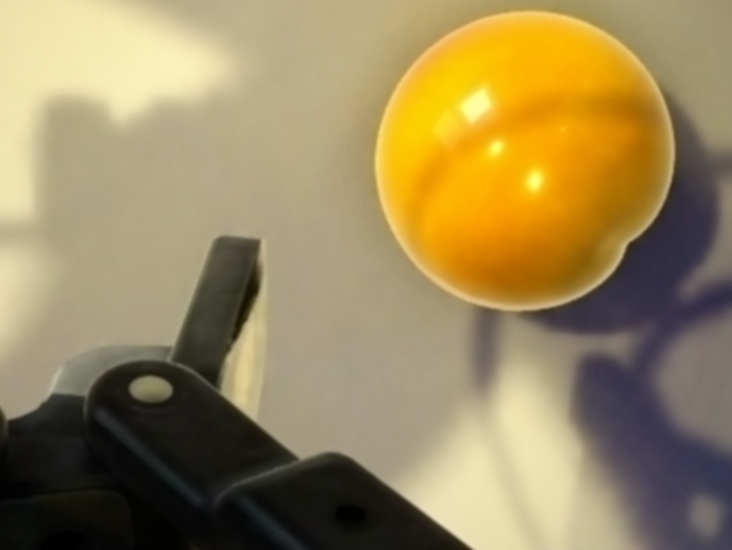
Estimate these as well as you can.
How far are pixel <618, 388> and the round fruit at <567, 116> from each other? 101 mm
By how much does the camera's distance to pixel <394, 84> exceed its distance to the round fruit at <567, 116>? 49 mm
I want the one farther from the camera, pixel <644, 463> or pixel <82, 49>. pixel <644, 463>
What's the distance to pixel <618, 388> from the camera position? 300 mm
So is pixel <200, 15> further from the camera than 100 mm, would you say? yes
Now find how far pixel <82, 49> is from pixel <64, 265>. 54 mm
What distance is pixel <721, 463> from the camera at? 308 mm
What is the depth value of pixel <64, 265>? 290 mm
